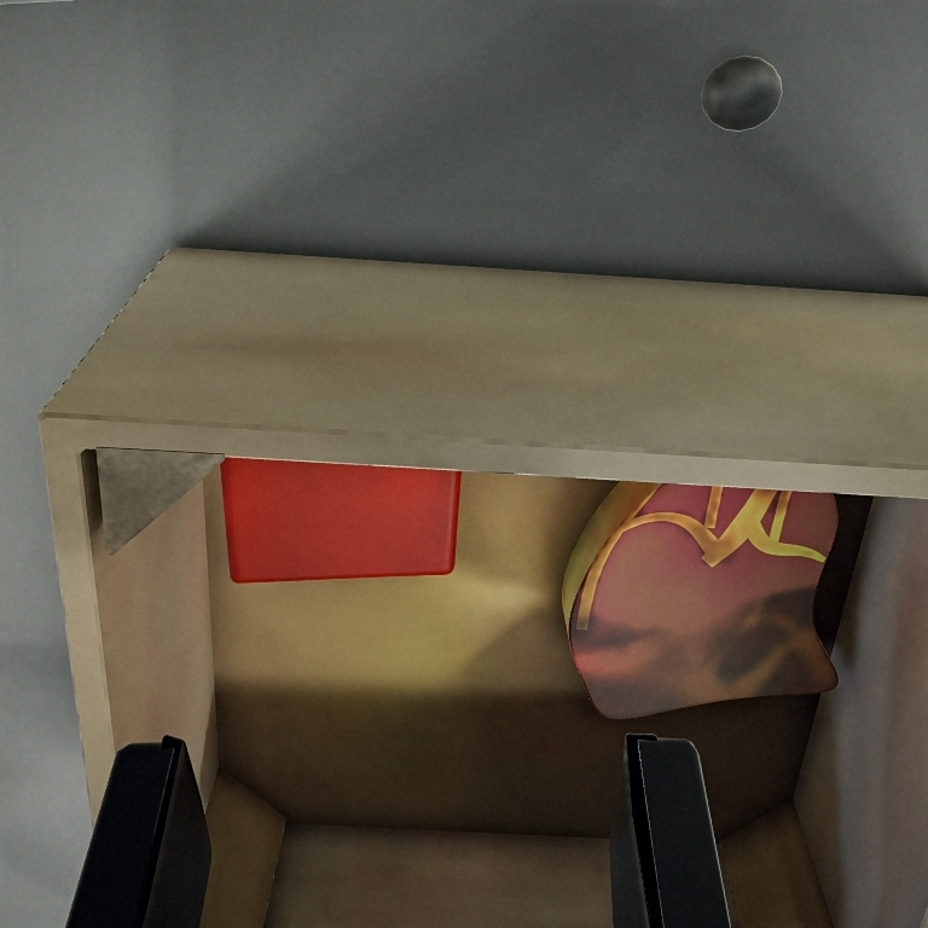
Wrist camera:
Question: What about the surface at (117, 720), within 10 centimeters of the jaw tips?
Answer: yes

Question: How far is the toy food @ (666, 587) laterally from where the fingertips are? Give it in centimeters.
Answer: right by 4.2 centimeters

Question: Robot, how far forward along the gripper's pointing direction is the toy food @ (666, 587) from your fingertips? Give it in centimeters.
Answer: 6.7 centimeters

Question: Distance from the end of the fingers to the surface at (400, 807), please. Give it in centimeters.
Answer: 12.5 centimeters

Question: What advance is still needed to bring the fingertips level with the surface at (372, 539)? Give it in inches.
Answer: 1.9 inches

